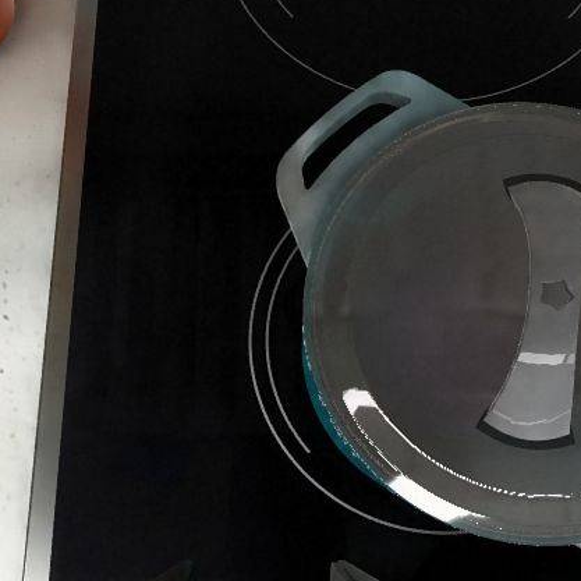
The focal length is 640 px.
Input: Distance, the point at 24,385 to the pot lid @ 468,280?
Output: 17.5 cm
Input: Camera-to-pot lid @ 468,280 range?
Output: 15.7 cm
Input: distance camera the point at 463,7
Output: 27.7 cm
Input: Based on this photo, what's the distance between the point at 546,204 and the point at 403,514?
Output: 12.6 cm
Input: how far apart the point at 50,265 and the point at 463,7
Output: 20.0 cm
